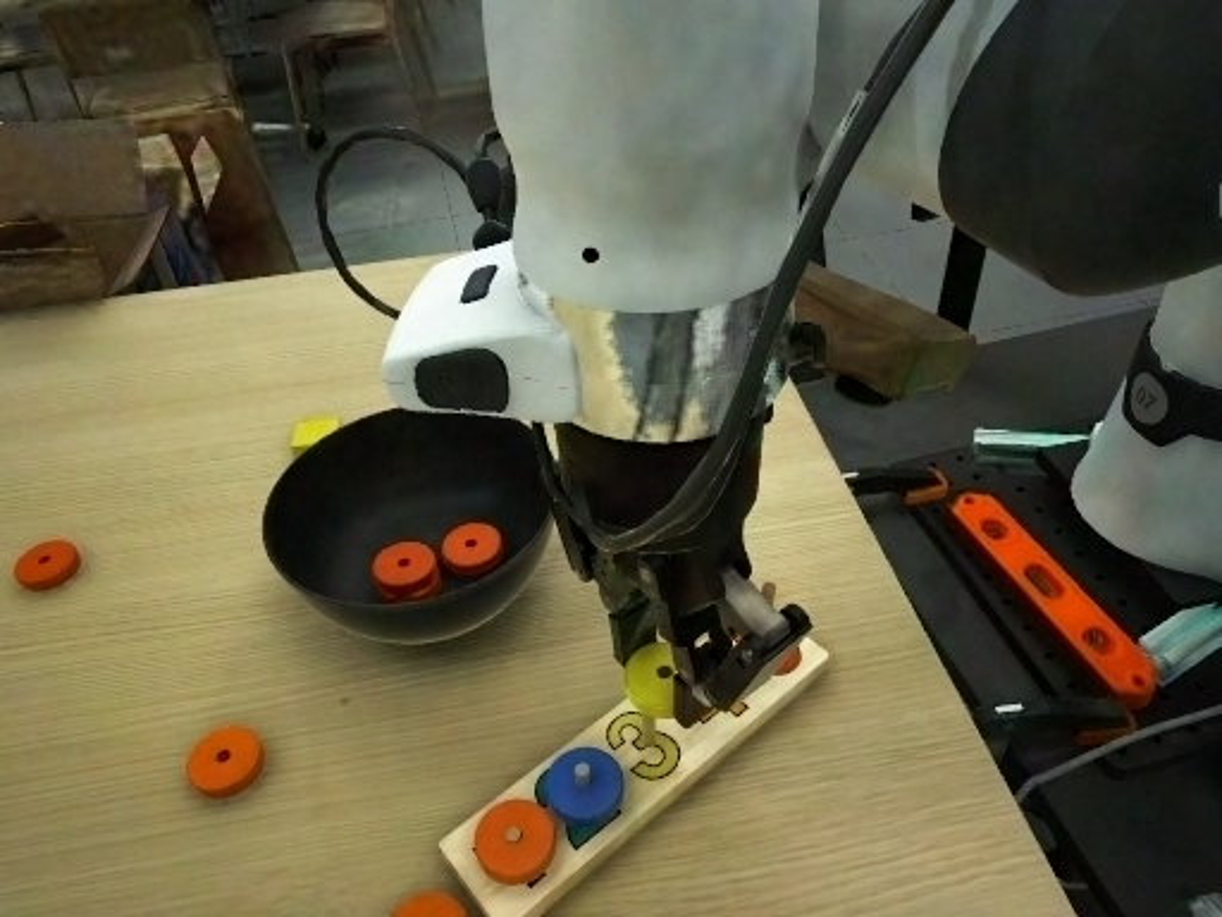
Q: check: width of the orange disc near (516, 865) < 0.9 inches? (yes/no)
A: No.
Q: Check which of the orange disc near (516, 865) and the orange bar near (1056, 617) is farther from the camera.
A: The orange bar.
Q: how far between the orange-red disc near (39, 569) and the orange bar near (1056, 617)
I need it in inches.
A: 26.5 inches.
